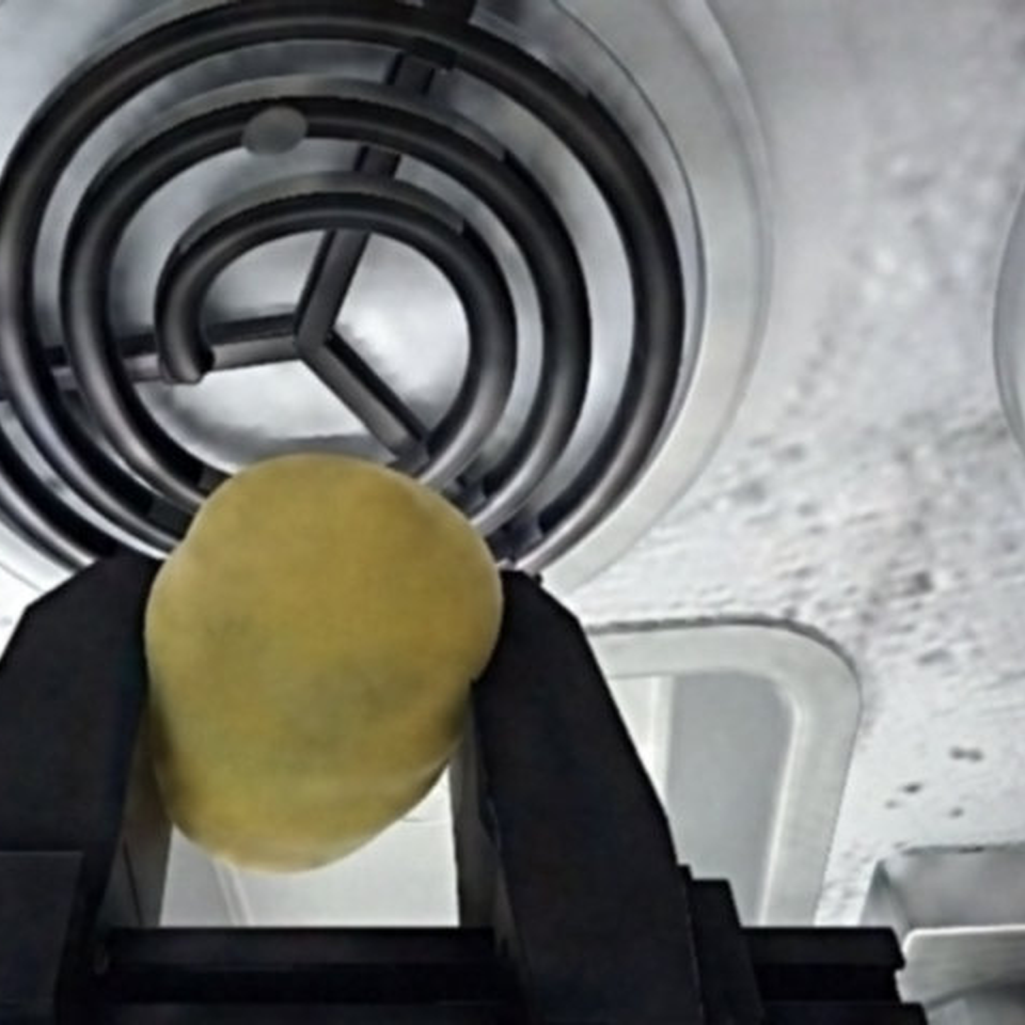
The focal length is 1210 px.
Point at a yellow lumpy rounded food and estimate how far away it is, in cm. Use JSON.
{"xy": [327, 707], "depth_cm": 10.3}
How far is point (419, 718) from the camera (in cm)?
10.7
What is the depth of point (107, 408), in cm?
16.7
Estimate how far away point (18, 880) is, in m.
0.094
